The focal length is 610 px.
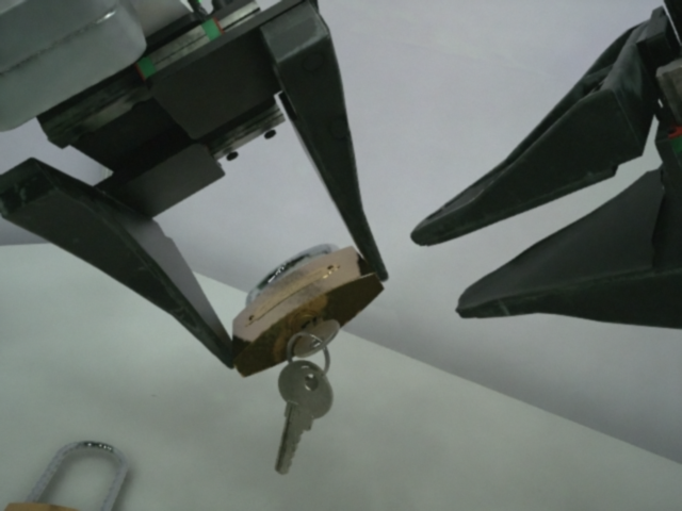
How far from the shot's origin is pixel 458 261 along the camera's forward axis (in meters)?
0.796

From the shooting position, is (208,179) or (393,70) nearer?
(208,179)

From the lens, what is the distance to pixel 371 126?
2.717ft

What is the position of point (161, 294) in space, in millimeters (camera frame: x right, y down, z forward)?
(-70, 15, 236)

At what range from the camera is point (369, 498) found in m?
0.443

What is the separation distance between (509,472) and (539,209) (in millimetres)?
338

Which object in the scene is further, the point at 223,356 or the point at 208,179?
the point at 208,179

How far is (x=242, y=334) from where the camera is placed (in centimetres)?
25.6

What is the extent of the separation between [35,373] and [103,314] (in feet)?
0.539

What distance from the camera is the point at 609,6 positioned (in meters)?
0.706

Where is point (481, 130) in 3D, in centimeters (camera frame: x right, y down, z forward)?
(17.7, -15.9, 77.1)

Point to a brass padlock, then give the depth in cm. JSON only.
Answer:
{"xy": [350, 284], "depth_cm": 24.0}

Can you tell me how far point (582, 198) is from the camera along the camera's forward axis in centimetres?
73.2

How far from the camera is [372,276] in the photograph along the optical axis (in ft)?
0.790

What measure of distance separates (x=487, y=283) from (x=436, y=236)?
0.103 ft

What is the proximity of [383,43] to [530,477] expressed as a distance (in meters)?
0.564

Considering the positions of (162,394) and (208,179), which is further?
(162,394)

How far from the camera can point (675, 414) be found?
71.3 cm
